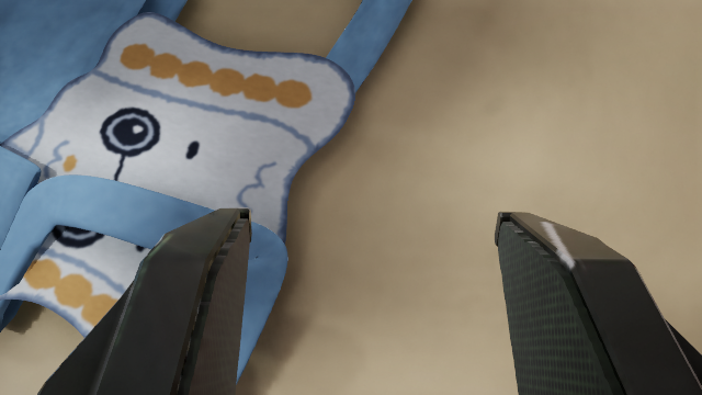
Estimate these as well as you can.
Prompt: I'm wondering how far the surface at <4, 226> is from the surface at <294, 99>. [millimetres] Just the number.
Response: 90

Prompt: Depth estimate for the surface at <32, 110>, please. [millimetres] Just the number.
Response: 220

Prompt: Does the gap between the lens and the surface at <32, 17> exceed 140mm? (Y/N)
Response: Y

